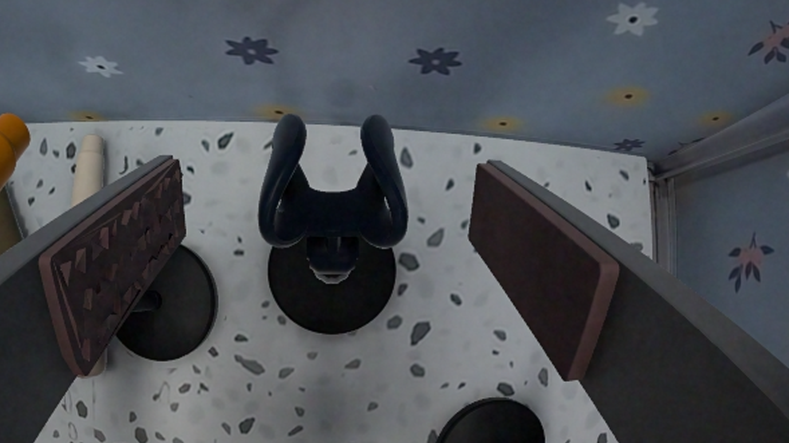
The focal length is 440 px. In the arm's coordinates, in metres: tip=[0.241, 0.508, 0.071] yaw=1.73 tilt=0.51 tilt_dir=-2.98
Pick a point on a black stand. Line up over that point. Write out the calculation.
Black stand: at (330, 268)
Where the gripper would land: (329, 218)
Error right in the image ≈ 0.001 m
Error up in the image ≈ -0.014 m
Image right, in the arm's axes = (cos(yaw), sin(yaw)) = (cos(1.73), sin(1.73)) = (-0.159, 0.987)
Image up, in the arm's axes = (-sin(yaw), cos(yaw)) = (-0.987, -0.159)
Move = error right × image right + error up × image up = 0.001 × (-0.159, 0.987) + (-0.014) × (-0.987, -0.159) = (0.014, 0.003) m
Goal = tip + move = (0.241, 0.508) + (0.014, 0.003) = (0.255, 0.511) m
Distance to move = √(0.014² + 0.003²) = 0.014 m
Lined up already (within 0.02 m)? 0.014 < 0.02, so yes
